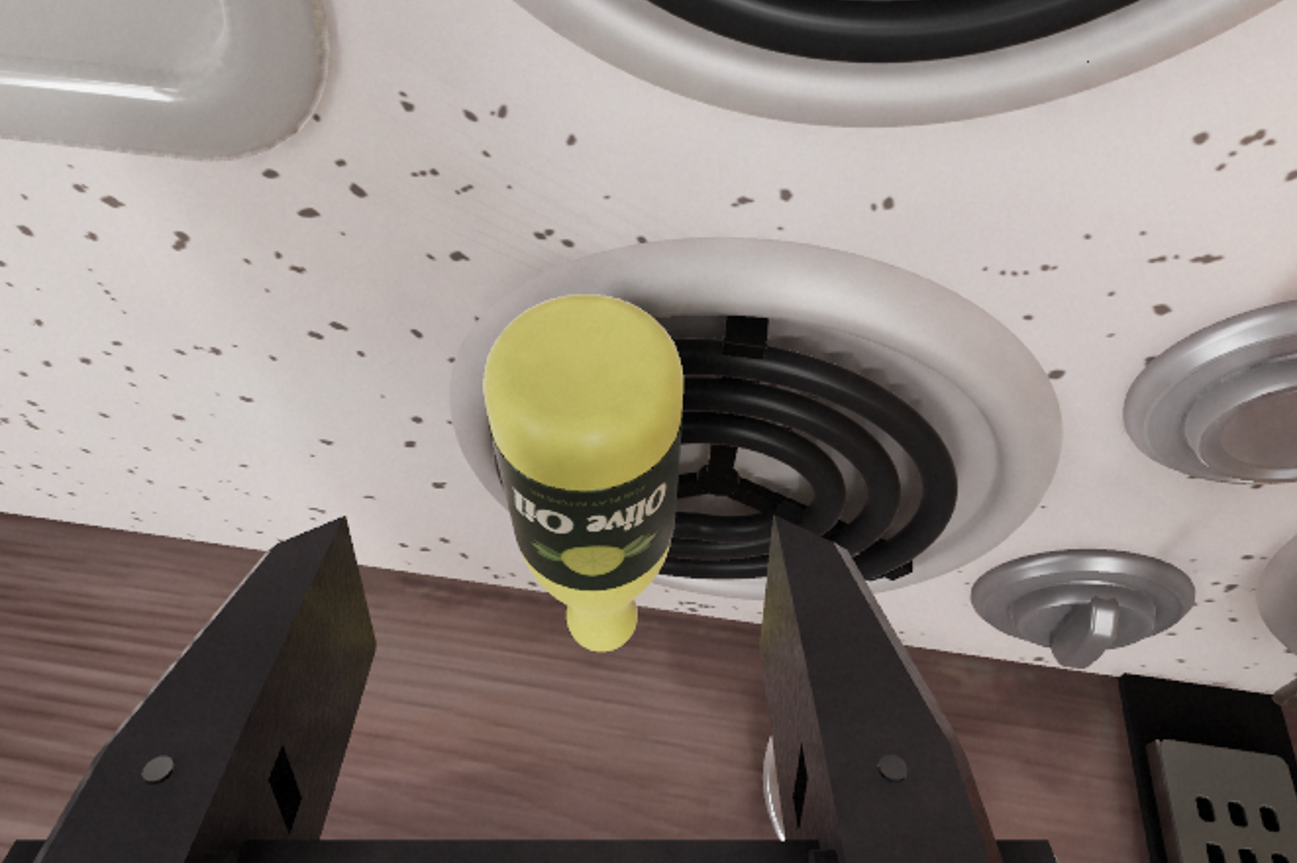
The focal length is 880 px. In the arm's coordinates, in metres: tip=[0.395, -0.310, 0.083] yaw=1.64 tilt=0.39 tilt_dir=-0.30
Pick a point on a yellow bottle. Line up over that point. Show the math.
Yellow bottle: at (570, 361)
Going straight down, the gripper lands at: (590, 460)
Gap right in the image: about -0.006 m
Gap up in the image: about 0.005 m
Image right, in the arm's axes = (cos(yaw), sin(yaw)) = (cos(1.64), sin(1.64)) = (-0.069, 0.998)
Image up, in the arm's axes = (-sin(yaw), cos(yaw)) = (-0.998, -0.069)
Move = gap right * image right + gap up * image up = -0.006 * (-0.069, 0.998) + 0.005 * (-0.998, -0.069) = (-0.005, -0.006) m
Target = tip + move = (0.395, -0.310) + (-0.005, -0.006) = (0.390, -0.316) m
Length of the move = sqrt((-0.005)^2 + (-0.006)^2) = 0.008 m
Lined up before the move (within 0.02 m)? 0.008 < 0.02, so yes
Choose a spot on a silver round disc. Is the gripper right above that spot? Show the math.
Silver round disc: at (1229, 373)
Going straight down, the gripper lands at: (590, 460)
Gap right in the image: about 0.108 m
Gap up in the image: about -0.013 m (as if seen from straight overhead; perspective puts the point's pixel above the landing spot)
Image right, in the arm's axes = (cos(yaw), sin(yaw)) = (cos(1.64), sin(1.64)) = (-0.069, 0.998)
Image up, in the arm's axes = (-sin(yaw), cos(yaw)) = (-0.998, -0.069)
Move = gap right * image right + gap up * image up = 0.108 * (-0.069, 0.998) + (-0.013) * (-0.998, -0.069) = (0.006, 0.109) m
Target = tip + move = (0.395, -0.310) + (0.006, 0.109) = (0.401, -0.201) m
Length of the move = sqrt(0.006^2 + 0.109^2) = 0.109 m
Lined up (within 0.02 m)? 0.109 >= 0.02, so no
